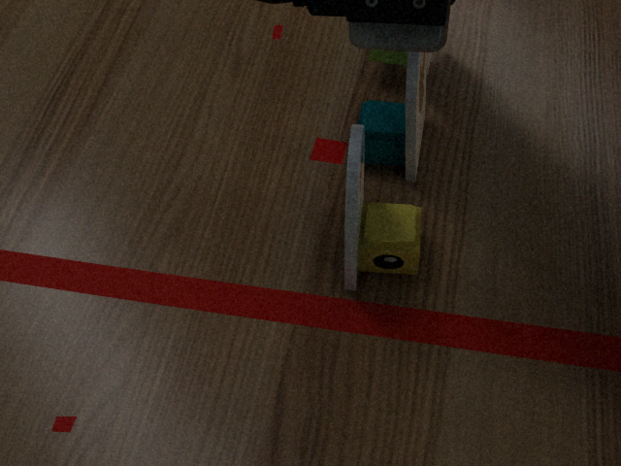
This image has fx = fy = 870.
Where along the depth axis is the spot at pixel (310, 409), counting from the camera? Report lengths in m. Format: JSON
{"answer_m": 0.415}
What distance is the spot at pixel (54, 294) from the camera at? Report lengths in m. Format: JSON
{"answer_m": 0.465}
How far apart, point to point, are the spot at pixel (348, 86) and the spot at pixel (256, 210)? Report lengths in m. Format: JSON
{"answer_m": 0.118}
What's the 3D distance the spot at pixel (54, 294) to the spot at pixel (132, 310)? Report lengths in m. Format: JSON
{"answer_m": 0.045}
Distance of the spot at pixel (145, 179) from the lens? Report lengths in m. Format: JSON
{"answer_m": 0.516}
